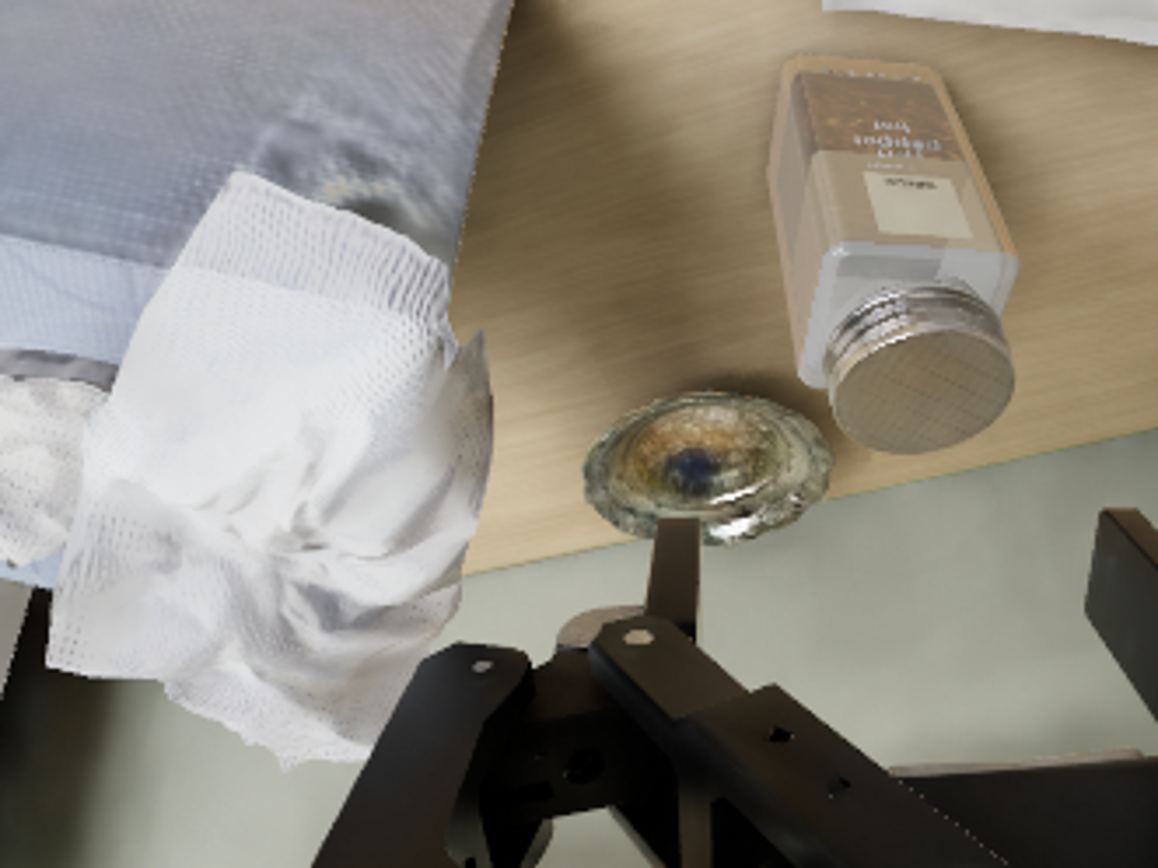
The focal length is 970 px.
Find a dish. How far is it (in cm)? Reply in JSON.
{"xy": [750, 470], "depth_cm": 37.4}
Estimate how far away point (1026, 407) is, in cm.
36.3
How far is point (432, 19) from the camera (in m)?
0.184
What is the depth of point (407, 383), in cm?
13.6
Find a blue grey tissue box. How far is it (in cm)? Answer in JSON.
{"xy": [274, 148], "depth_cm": 14.4}
